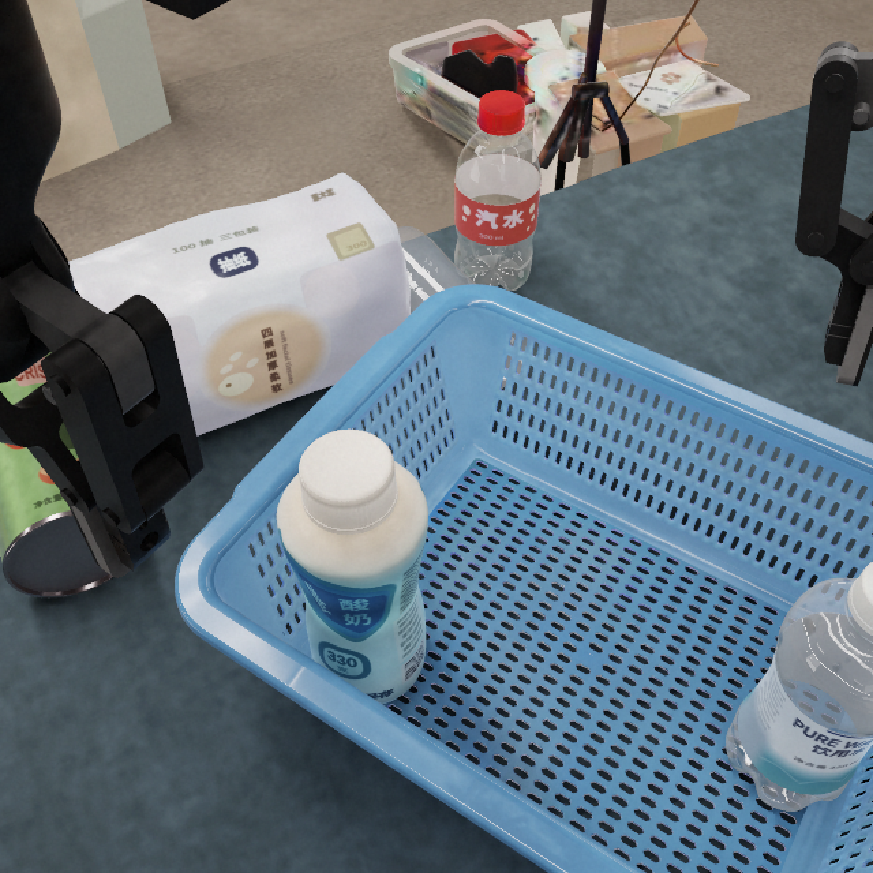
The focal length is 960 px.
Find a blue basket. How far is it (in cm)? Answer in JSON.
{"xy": [471, 385], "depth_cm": 58.5}
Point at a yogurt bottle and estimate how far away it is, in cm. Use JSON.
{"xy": [377, 639], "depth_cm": 44.3}
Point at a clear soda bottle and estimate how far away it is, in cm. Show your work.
Pixel: (490, 228)
Edge pixels: (454, 209), (538, 209)
Apparent size = 538 - 454 = 84 px
Physical size ~ 5.8 cm
Distance from the camera = focal length * physical size / apparent size = 960 * 5.8 / 84 = 66.3 cm
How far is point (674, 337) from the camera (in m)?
0.678
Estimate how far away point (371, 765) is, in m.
0.483
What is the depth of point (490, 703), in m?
0.500
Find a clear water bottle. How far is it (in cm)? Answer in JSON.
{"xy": [794, 741], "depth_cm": 41.4}
